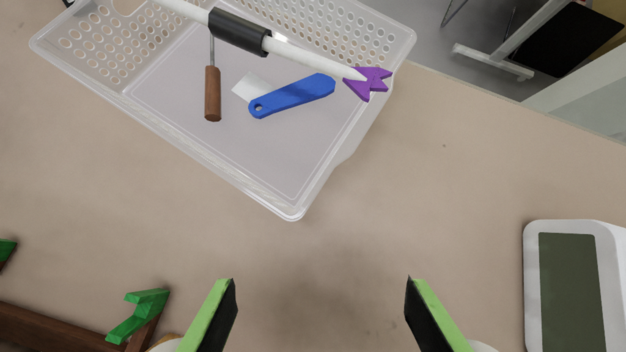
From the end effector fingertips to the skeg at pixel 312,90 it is 210 millimetres.
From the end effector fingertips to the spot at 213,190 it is 166 millimetres.
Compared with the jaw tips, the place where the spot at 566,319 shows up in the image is lower.
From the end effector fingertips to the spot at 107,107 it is 320 millimetres.
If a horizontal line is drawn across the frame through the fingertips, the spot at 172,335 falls below it.
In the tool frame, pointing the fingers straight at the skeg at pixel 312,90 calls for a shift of 4 millimetres to the left and 114 millimetres up.
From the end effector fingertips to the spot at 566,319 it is 233 millimetres.
